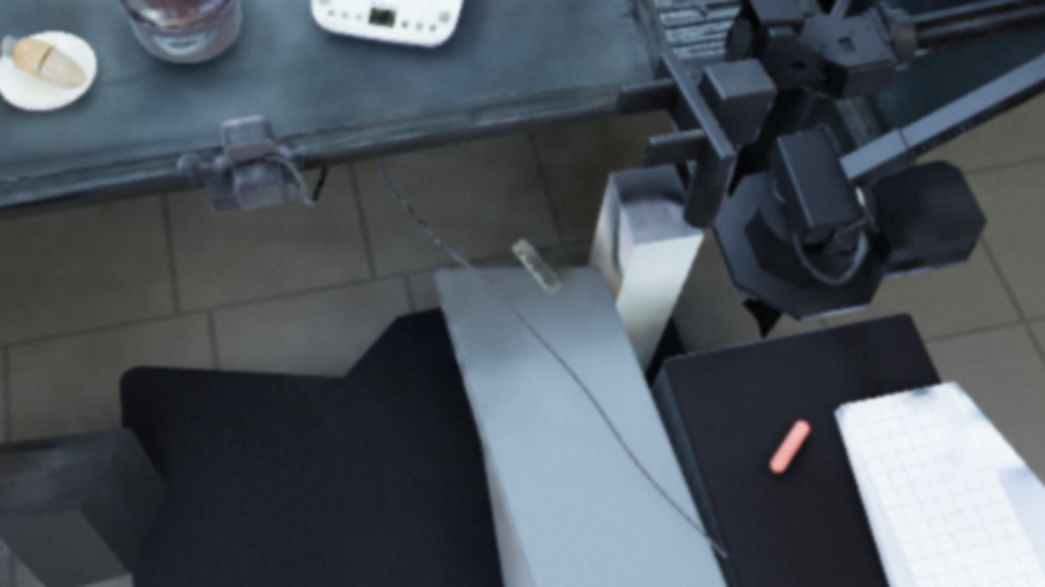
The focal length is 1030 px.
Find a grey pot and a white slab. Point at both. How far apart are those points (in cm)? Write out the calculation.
Grey pot: pixel (203, 42), depth ≈ 101.0 cm
White slab: pixel (1006, 574), depth ≈ 107.3 cm
Offset in the image plane ≈ 97.9 cm
Depth offset = 107.3 - 101.0 = 6.3 cm
Total distance = sqrt(offset in the image plane^2 + depth offset^2) = sqrt(97.9^2 + 6.3^2) = 98.1 cm
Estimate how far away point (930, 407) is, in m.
1.155
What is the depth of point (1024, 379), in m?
1.750
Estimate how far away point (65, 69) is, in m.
1.019
